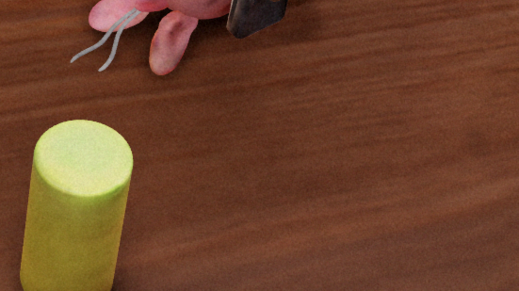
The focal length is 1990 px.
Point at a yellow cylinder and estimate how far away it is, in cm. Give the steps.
Position in the image: (74, 202)
Edges: (28, 202), (124, 213)
Size in the image = √((124 - 28)² + (213 - 202)²) = 97 px
Physical size ≈ 2.9 cm
Depth = focal length × physical size / size in the image = 1990 × 2.9 / 97 = 59.5 cm
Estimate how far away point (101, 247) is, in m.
0.60
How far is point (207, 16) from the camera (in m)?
0.71
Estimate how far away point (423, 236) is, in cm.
66.4
